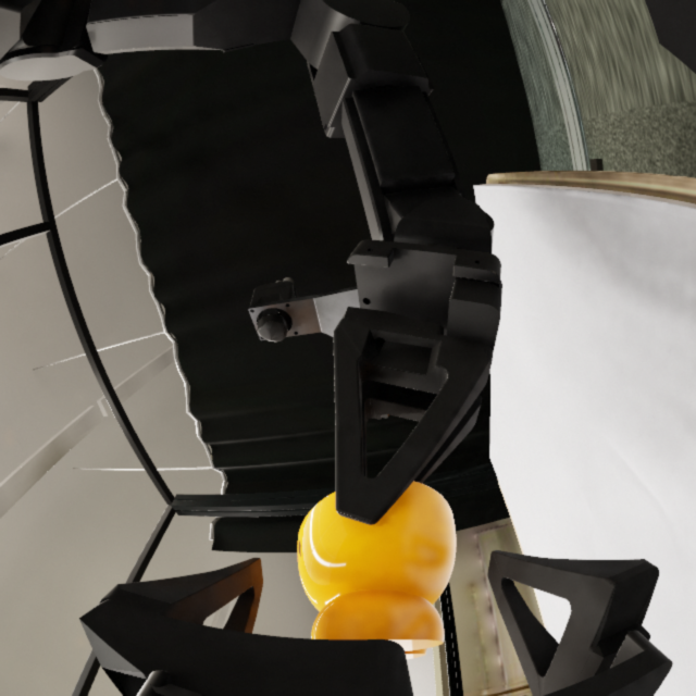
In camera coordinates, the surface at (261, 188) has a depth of 1224 mm.
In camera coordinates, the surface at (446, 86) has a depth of 1010 mm.
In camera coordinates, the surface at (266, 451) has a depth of 1586 mm.
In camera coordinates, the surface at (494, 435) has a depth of 586 mm.
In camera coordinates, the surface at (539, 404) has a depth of 351 mm.
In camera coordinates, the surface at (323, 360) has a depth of 1467 mm.
